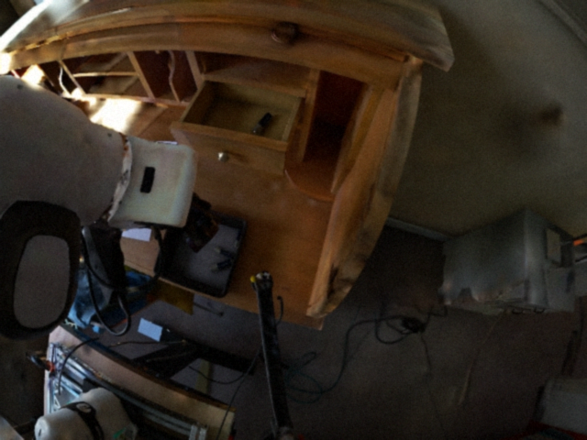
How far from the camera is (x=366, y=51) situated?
262 mm

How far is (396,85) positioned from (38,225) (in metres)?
0.367

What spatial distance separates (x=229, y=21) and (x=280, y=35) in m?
0.076

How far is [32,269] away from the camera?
3.67 inches

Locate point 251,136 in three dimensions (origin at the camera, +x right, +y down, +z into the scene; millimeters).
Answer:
(-63, -127, 373)

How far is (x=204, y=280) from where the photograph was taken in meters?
0.530

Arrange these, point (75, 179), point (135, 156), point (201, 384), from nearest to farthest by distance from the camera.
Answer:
point (75, 179)
point (135, 156)
point (201, 384)

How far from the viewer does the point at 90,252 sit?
217 millimetres

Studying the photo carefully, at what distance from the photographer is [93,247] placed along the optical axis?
0.694 ft

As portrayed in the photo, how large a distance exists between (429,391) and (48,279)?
171.4 centimetres

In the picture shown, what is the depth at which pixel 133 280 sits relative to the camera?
63.9 cm

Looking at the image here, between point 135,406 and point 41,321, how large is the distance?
0.539 meters

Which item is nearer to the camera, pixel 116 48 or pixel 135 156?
pixel 135 156

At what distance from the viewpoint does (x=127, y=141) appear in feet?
0.572

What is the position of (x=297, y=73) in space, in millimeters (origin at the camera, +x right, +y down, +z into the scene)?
(7, -261, 407)

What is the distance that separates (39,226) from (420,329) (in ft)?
5.149

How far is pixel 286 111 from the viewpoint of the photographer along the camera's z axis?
47.7 centimetres

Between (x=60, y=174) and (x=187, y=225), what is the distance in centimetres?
17.2

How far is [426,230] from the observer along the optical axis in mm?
1332

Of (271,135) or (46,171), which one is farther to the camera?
(271,135)

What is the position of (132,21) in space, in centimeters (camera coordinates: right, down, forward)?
(-24.8, -30.6, 25.6)

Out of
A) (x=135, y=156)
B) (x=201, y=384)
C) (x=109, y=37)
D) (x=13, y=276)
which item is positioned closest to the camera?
(x=13, y=276)
